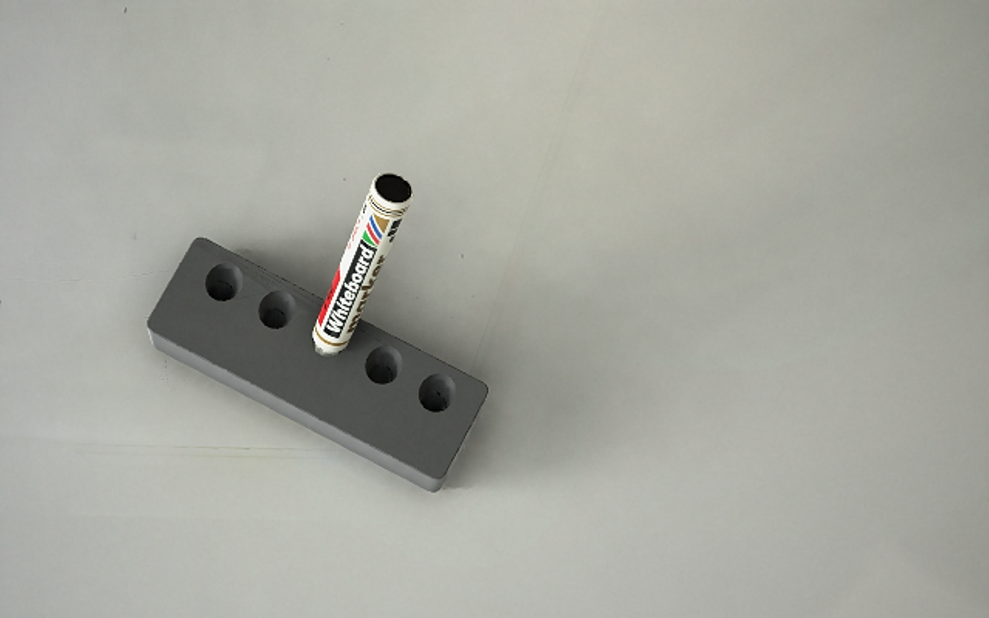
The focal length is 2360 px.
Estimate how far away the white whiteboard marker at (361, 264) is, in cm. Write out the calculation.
Physical span ~ 1.6 cm
Edge pixels: (343, 257), (378, 271)
Span in the image = sqrt((378 - 343)**2 + (271 - 257)**2) = 38 px
Depth = focal length * physical span / span in the image = 2360 * 1.6 / 38 = 99.4 cm
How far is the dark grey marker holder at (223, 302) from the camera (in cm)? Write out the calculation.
Physical span ~ 14.6 cm
Edge pixels: (167, 286), (465, 441)
Span in the image = sqrt((465 - 167)**2 + (441 - 286)**2) = 336 px
Depth = focal length * physical span / span in the image = 2360 * 14.6 / 336 = 102.5 cm
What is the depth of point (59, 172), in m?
1.07
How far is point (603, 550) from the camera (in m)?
1.04
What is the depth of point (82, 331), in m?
1.05
